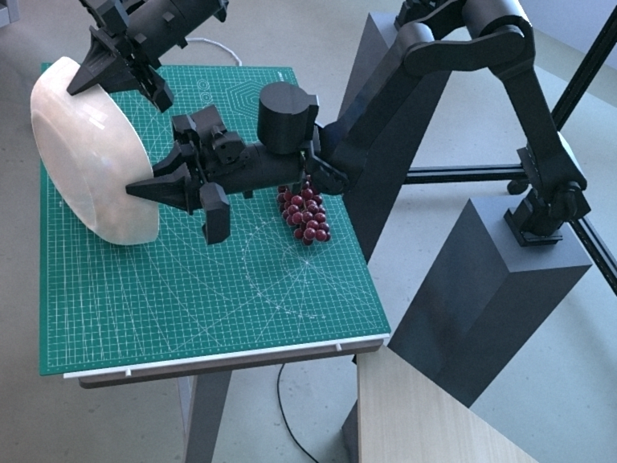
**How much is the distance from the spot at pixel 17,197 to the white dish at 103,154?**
Around 49.6 in.

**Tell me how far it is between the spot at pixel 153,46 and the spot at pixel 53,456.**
Around 40.4 in.

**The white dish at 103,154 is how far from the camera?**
Around 28.3 in.

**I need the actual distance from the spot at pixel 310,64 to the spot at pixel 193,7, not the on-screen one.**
Around 72.7 in.

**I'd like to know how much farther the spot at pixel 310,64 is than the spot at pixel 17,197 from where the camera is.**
Around 28.2 in.

